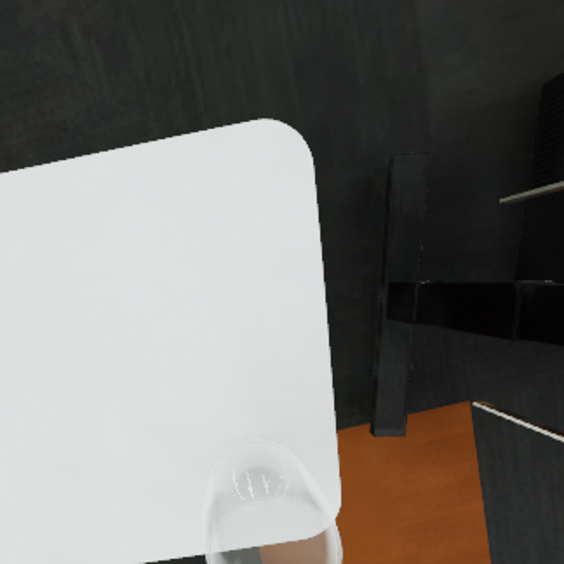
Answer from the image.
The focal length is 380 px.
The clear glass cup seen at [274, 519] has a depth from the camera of 0.291 meters.
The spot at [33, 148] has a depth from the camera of 0.861 meters.
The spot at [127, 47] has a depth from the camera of 0.911 meters.
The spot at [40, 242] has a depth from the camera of 0.288 meters.
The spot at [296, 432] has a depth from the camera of 0.325 meters.
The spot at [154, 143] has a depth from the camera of 0.309 meters.
